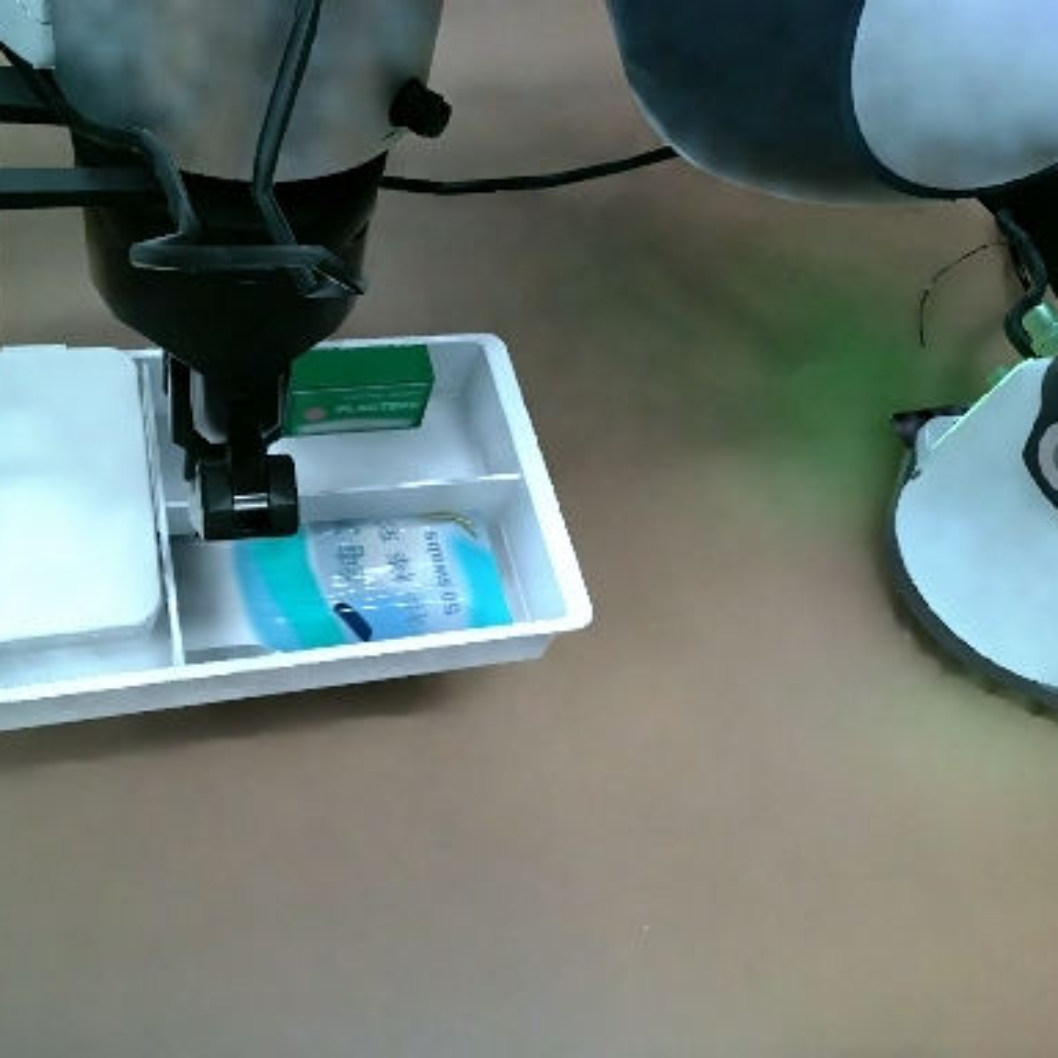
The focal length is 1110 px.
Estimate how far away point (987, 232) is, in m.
0.784
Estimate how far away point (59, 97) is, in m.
0.248
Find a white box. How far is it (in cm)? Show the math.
Pixel: (17, 494)
Opposite edges: (22, 347), (54, 649)
Size in the image = √((54 − 22)² + (649 − 347)²) = 304 px
Physical size ≈ 11.3 cm
Depth = focal length × physical size / size in the image = 1110 × 11.3 / 304 = 41.3 cm
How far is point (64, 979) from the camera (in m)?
0.416
